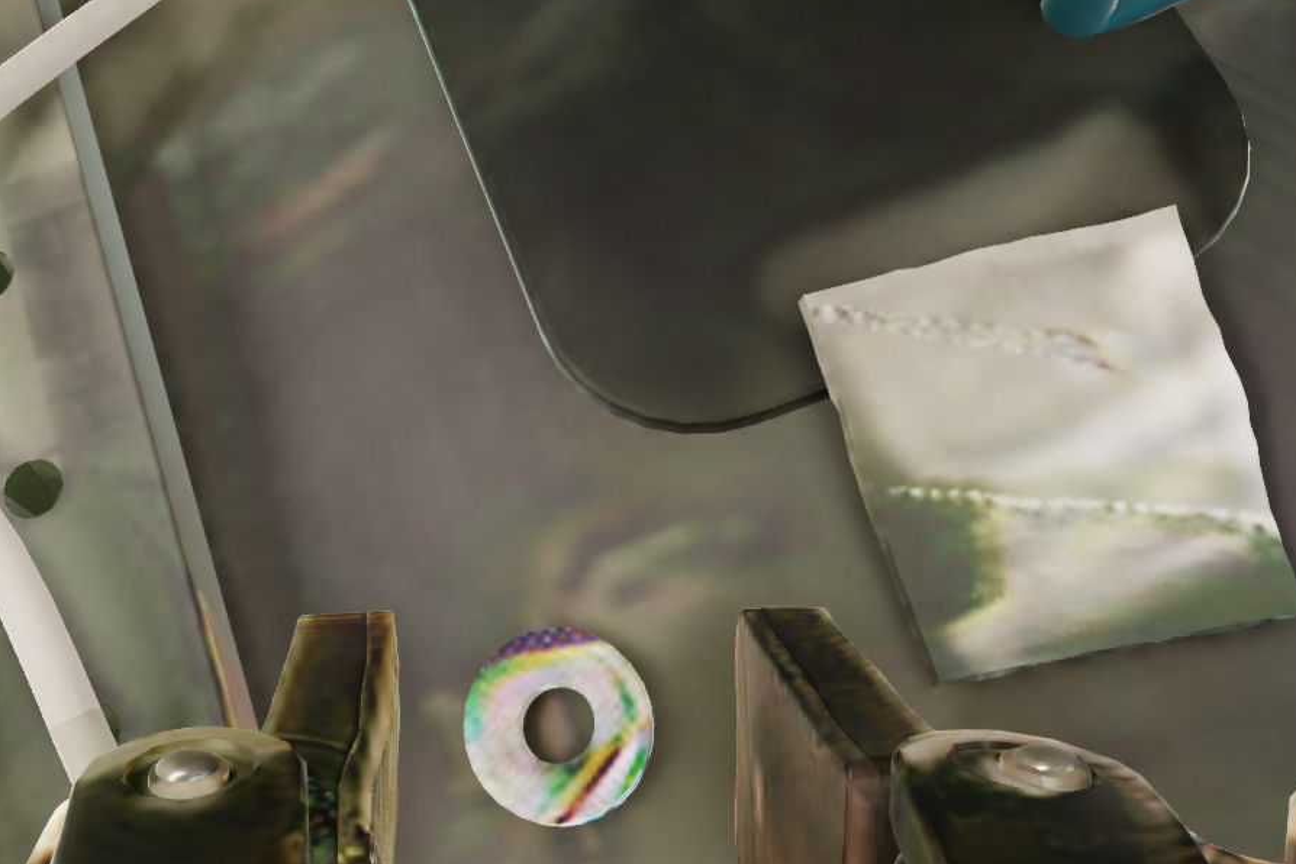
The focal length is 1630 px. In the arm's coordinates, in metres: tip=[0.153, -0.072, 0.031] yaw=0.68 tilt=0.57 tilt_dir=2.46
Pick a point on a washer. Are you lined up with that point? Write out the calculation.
Washer: pixel (625, 715)
Where the gripper would land: (599, 794)
Offset right in the image ≈ 0.002 m
Offset up in the image ≈ 0.007 m
Image right, in the arm's axes = (cos(yaw), sin(yaw)) = (cos(0.68), sin(0.68)) = (0.778, 0.629)
Image up, in the arm's axes = (-sin(yaw), cos(yaw)) = (-0.629, 0.778)
Move = offset right × image right + offset up × image up = 0.002 × (0.778, 0.629) + 0.007 × (-0.629, 0.778) = (-0.003, 0.007) m
Target = tip + move = (0.153, -0.072) + (-0.003, 0.007) = (0.150, -0.065) m
Distance to move = √((-0.003)² + 0.007²) = 0.008 m
Lined up (within 0.02 m)? 0.008 < 0.02, so yes
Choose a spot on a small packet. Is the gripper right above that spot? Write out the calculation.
Small packet: pixel (987, 490)
Where the gripper would land: (599, 794)
Offset right in the image ≈ 0.039 m
Offset up in the image ≈ 0.029 m
Image right, in the arm's axes = (cos(yaw), sin(yaw)) = (cos(0.68), sin(0.68)) = (0.778, 0.629)
Image up, in the arm's axes = (-sin(yaw), cos(yaw)) = (-0.629, 0.778)
Move = offset right × image right + offset up × image up = 0.039 × (0.778, 0.629) + 0.029 × (-0.629, 0.778) = (0.012, 0.047) m
Target = tip + move = (0.153, -0.072) + (0.012, 0.047) = (0.165, -0.025) m
Distance to move = √(0.012² + 0.047²) = 0.049 m
Lined up (within 0.02 m)? 0.049 ≥ 0.02, so no
